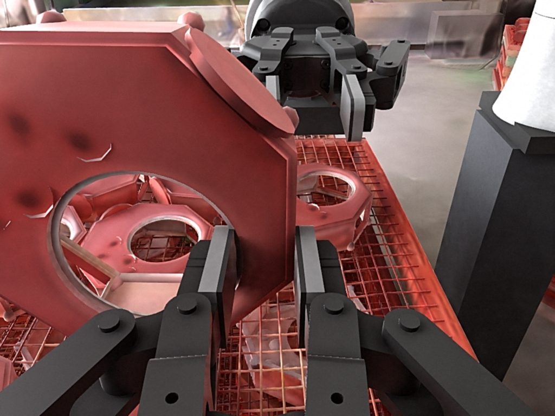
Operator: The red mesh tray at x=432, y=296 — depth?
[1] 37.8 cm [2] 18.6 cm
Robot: [1]
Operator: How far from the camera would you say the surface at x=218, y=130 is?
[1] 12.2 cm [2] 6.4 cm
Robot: [1]
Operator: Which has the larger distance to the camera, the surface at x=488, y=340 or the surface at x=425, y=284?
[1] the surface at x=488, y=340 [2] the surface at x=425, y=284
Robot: [1]
